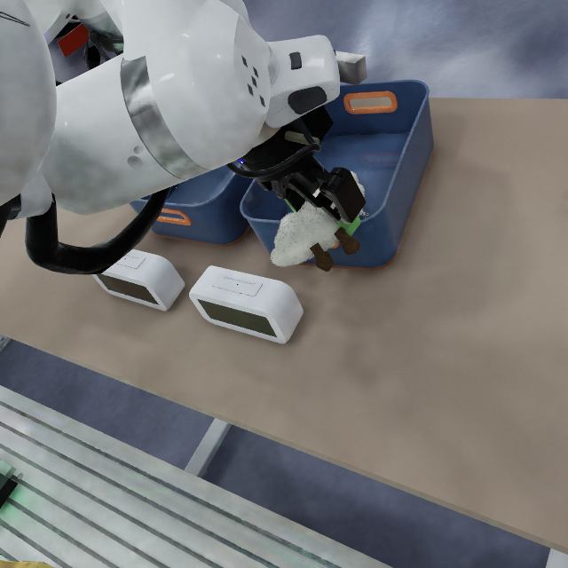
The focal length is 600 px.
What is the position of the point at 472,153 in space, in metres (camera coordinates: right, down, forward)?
(0.264, -0.182, 0.834)

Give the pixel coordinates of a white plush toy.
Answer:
[303,231]

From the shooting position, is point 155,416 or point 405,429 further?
point 155,416

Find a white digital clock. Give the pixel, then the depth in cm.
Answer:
[269,303], 68.9 cm

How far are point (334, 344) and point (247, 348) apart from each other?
11.4cm

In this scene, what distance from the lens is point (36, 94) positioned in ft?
0.68

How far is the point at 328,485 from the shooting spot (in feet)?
5.02

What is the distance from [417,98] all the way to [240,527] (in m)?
0.63

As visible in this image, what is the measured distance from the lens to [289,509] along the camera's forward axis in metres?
1.53

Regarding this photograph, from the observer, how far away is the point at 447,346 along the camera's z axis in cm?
65.4

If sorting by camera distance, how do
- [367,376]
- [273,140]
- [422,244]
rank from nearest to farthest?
[273,140], [367,376], [422,244]

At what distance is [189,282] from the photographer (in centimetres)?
86.1

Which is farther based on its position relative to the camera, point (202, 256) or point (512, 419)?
point (202, 256)

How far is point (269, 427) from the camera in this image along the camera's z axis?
0.67m

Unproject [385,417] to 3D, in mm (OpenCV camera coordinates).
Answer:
(107, 140, 625)

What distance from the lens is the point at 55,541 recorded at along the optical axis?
83.6 centimetres

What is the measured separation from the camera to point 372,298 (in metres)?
0.73

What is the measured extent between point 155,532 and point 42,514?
19.7 centimetres

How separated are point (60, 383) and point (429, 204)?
1.69 m
